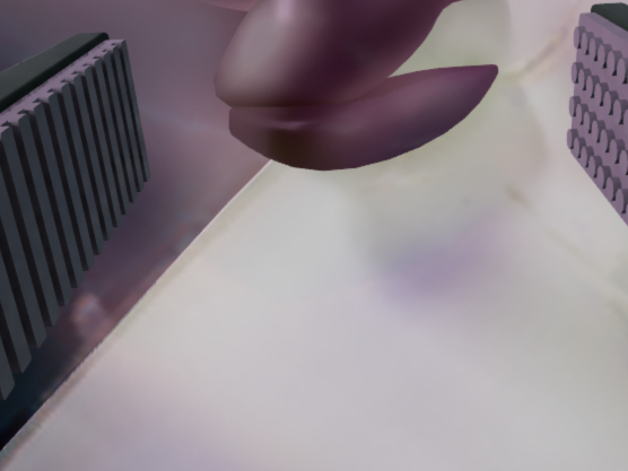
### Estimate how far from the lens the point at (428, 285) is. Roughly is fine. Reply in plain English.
That's 0.16 m.

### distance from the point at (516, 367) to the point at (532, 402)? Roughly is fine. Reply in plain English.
Looks like 0.01 m.

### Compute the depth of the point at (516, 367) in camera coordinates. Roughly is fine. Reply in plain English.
Approximately 0.16 m.

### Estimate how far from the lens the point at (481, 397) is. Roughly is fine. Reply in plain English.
Approximately 0.17 m.

